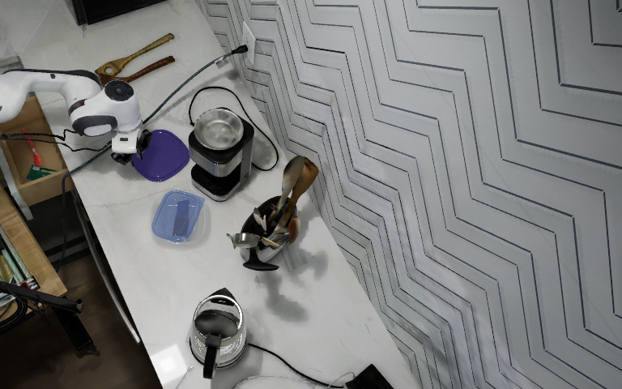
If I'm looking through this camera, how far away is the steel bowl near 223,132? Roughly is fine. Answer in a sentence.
From the viewpoint of this photo, the steel bowl near 223,132 is 6 ft away.
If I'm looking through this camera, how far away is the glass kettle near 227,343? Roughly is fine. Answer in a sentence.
From the viewpoint of this photo, the glass kettle near 227,343 is 5 ft away.
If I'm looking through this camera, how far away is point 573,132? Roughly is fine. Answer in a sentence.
From the viewpoint of this photo, point 573,132 is 3 ft away.
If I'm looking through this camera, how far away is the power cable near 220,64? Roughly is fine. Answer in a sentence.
From the viewpoint of this photo, the power cable near 220,64 is 7 ft away.
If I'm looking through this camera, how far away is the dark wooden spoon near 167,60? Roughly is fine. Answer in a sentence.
From the viewpoint of this photo, the dark wooden spoon near 167,60 is 7 ft away.
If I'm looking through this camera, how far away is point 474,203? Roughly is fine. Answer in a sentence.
From the viewpoint of this photo, point 474,203 is 4 ft away.
